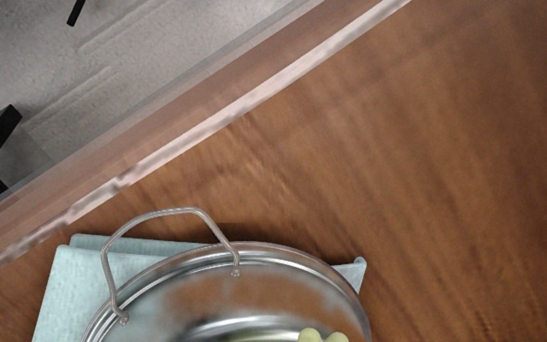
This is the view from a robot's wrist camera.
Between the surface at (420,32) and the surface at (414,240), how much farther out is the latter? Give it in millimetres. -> Approximately 31 millimetres
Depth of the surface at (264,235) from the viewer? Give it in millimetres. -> Approximately 191 millimetres
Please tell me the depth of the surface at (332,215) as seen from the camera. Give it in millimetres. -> Approximately 191 millimetres
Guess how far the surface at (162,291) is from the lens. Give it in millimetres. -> Approximately 168 millimetres
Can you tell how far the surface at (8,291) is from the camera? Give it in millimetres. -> Approximately 187 millimetres
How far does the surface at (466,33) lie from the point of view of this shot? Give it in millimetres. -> Approximately 170 millimetres
